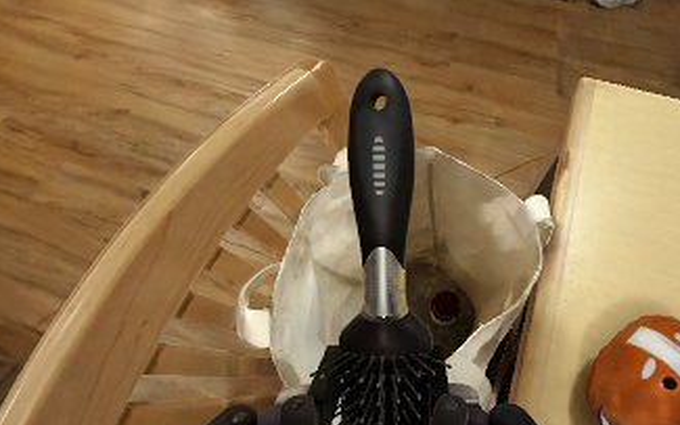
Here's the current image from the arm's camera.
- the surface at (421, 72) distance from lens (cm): 142
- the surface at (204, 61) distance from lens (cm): 169
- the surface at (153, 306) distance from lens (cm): 31
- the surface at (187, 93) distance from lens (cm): 162
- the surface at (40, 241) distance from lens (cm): 145
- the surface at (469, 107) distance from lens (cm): 130
